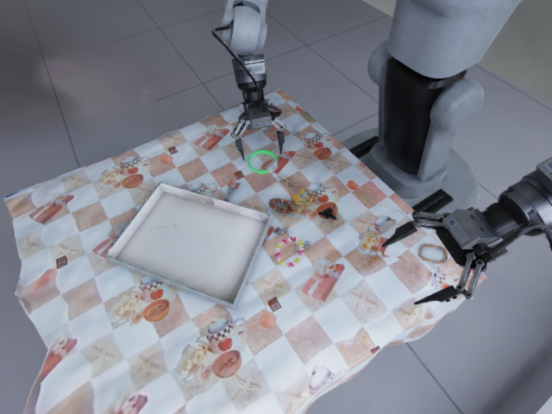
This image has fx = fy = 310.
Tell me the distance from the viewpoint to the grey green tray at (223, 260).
about 68.9 centimetres

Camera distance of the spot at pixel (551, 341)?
about 108.1 centimetres

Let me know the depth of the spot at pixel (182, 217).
about 75.2 centimetres

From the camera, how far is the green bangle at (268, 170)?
about 82.4 centimetres

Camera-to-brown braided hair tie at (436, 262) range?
about 68.2 centimetres

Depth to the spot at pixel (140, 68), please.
about 201.6 centimetres

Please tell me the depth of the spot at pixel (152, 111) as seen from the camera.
about 177.4 centimetres

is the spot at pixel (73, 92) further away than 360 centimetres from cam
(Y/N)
N

